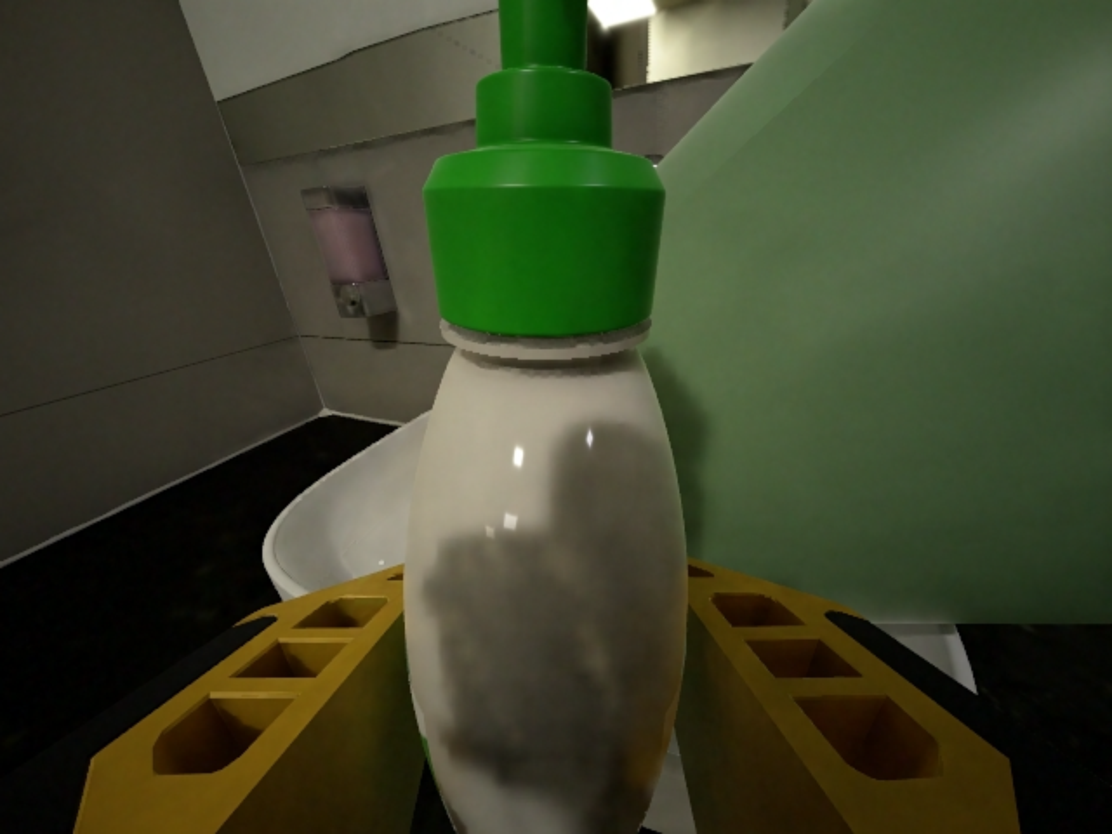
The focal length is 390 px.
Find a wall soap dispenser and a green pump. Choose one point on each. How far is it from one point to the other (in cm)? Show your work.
Wall soap dispenser: pixel (355, 251), depth ≈ 53.6 cm
Green pump: pixel (527, 244), depth ≈ 3.7 cm
Difference in the image plane ≈ 35.0 cm
Depth difference = 53.6 - 3.7 = 49.9 cm
Straight-line distance = √(difference in the image plane² + depth difference²) = √(35.0² + 49.9²) = 61.0 cm
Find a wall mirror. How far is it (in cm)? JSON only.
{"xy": [369, 96], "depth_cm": 47.6}
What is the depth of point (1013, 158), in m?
0.082
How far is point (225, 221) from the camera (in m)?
0.604
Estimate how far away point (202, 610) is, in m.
0.376
